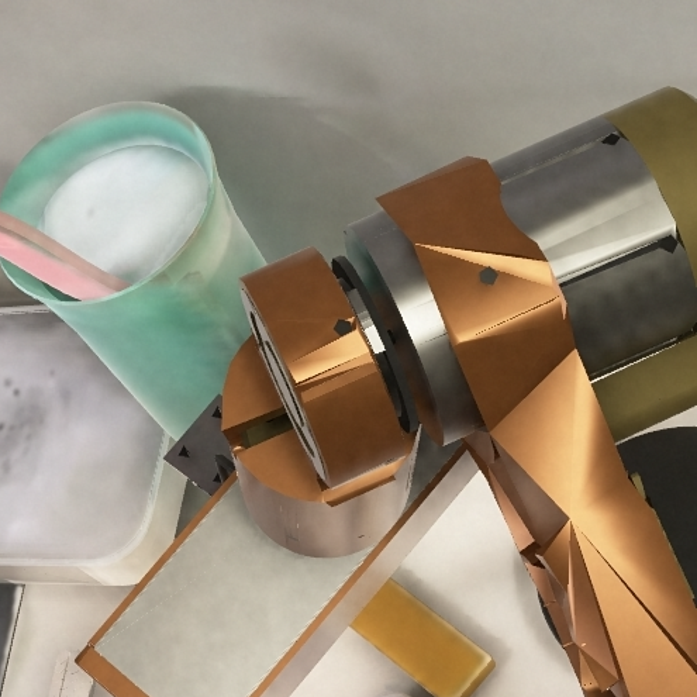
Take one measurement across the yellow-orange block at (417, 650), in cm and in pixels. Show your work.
Actual size ≈ 2.3 cm
Edges: (402, 670), (443, 619)
Size in pixels = √((443 − 402)² + (670 − 619)²) = 65 px
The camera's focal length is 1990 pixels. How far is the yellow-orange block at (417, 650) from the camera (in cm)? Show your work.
Depth = focal length × actual size / size in pixels = 1990 × 2.3 / 65 = 70.4 cm
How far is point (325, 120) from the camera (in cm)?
67.3
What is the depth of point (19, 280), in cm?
64.2
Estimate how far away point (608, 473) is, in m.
0.38
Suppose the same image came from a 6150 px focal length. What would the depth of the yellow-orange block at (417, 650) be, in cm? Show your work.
Depth = focal length × actual size / size in pixels = 6150 × 2.3 / 65 = 217.6 cm
